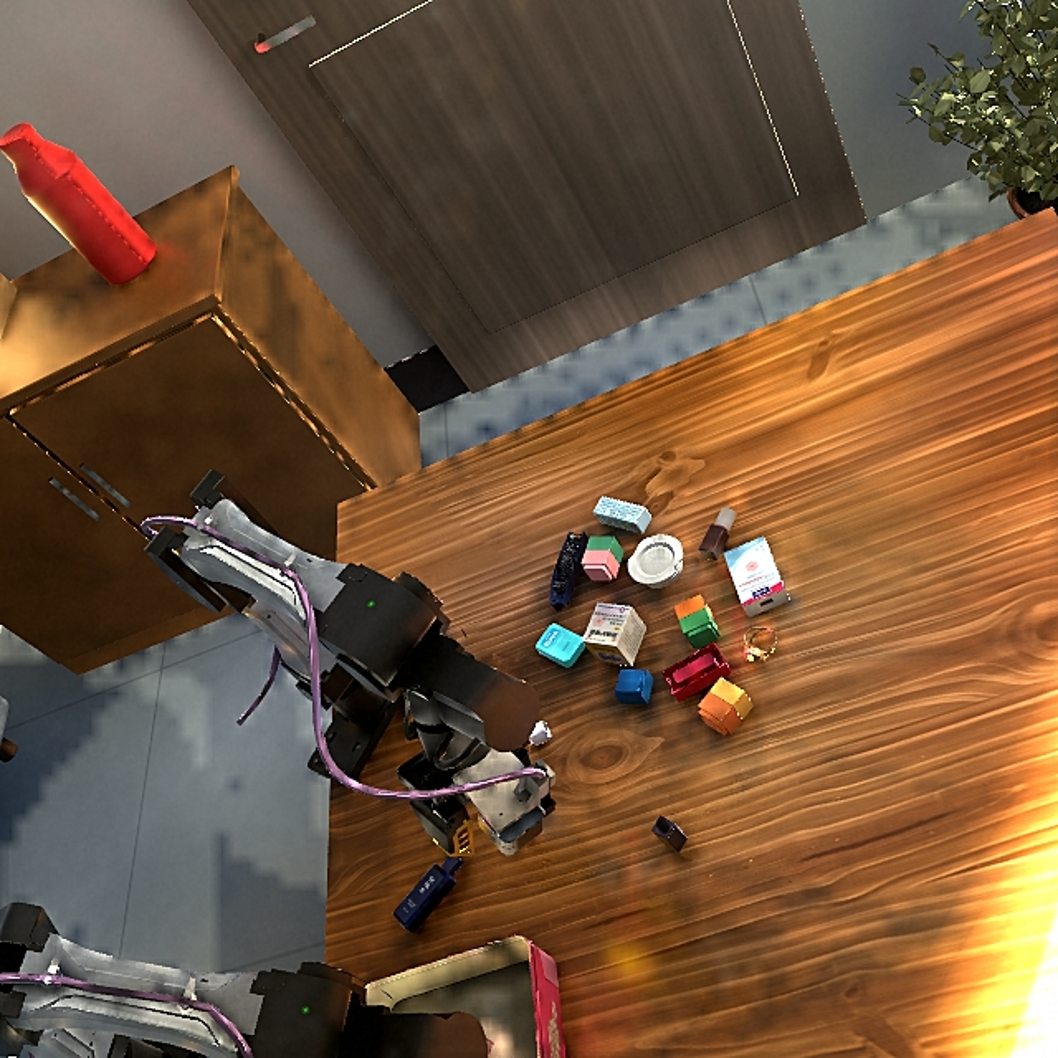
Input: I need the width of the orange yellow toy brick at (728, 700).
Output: 0.04 metres
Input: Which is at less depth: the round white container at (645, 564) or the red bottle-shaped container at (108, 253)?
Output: the round white container
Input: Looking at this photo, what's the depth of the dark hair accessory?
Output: 1.38 metres
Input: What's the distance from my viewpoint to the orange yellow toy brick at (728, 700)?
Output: 1.17 metres
